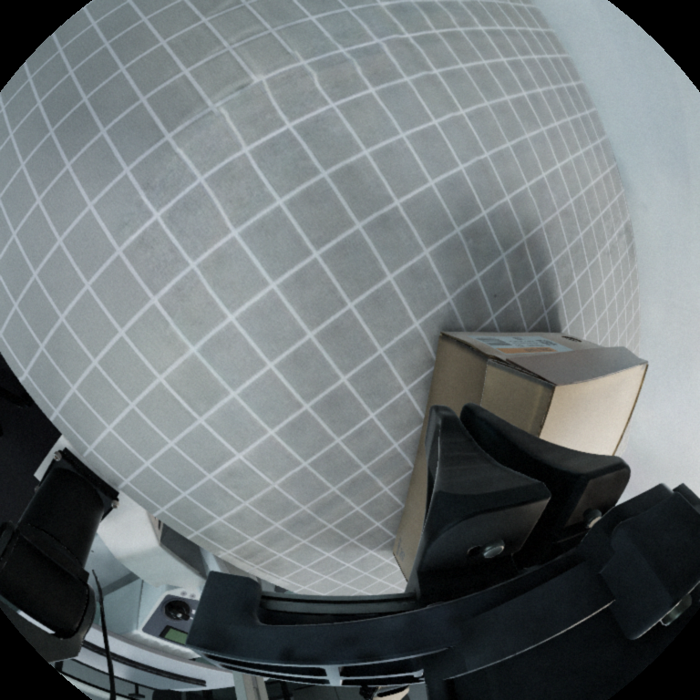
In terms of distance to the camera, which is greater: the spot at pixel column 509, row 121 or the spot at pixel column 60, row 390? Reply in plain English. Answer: Farther: the spot at pixel column 509, row 121
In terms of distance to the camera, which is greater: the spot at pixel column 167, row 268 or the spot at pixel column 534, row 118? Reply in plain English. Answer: Farther: the spot at pixel column 534, row 118
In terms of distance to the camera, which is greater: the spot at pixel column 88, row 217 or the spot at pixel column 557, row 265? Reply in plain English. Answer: Farther: the spot at pixel column 557, row 265
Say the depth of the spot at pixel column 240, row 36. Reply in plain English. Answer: Roughly 13.2 cm.
